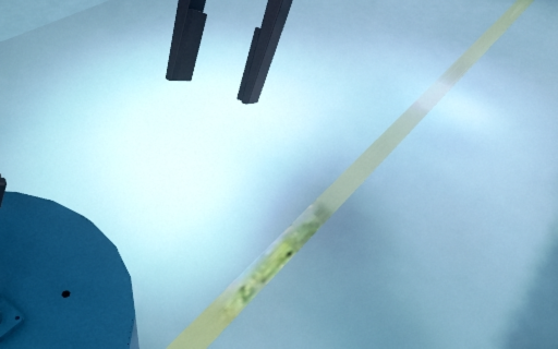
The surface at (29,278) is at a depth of 85.0 centimetres.
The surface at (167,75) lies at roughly 30.7 centimetres from the camera.
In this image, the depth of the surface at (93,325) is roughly 80.5 centimetres.
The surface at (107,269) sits 87.9 centimetres from the camera.
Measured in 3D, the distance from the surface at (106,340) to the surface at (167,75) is 59.9 centimetres.
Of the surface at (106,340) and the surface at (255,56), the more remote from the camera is the surface at (106,340).
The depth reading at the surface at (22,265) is 86.6 centimetres.
